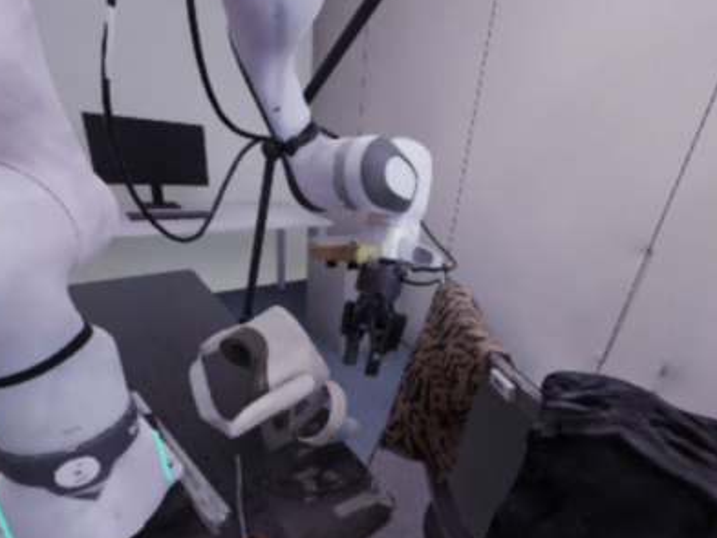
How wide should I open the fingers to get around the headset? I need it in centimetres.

17.5

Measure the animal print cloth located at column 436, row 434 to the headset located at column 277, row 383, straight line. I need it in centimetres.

20.7

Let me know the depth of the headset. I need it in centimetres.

47.4

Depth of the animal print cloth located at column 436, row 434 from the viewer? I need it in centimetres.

42.3

